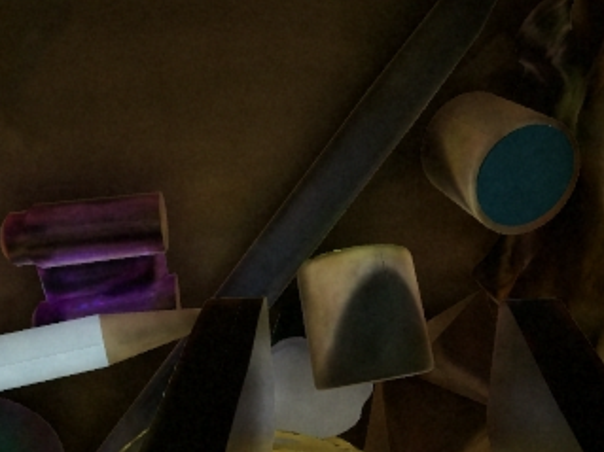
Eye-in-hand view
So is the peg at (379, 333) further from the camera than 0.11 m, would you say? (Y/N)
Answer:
N
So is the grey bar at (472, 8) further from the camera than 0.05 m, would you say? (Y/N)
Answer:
Y
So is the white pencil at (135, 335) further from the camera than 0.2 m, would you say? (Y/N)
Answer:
N
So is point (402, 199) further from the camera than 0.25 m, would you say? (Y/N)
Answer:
N
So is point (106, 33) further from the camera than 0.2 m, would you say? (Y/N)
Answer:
N
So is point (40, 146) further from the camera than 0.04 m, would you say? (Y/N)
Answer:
Y
